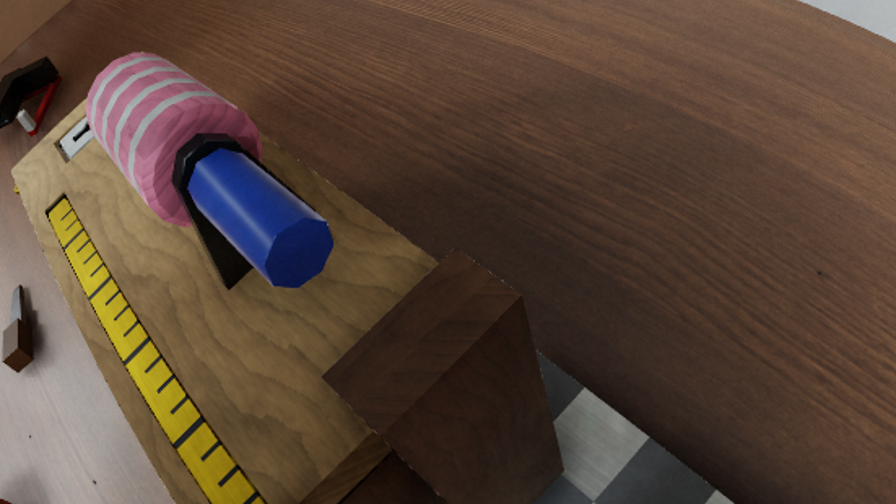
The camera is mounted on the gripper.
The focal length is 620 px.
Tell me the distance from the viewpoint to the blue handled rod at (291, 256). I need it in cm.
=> about 10.7 cm
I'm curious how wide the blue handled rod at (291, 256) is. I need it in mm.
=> about 15 mm
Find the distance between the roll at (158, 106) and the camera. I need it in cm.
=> about 12.1 cm
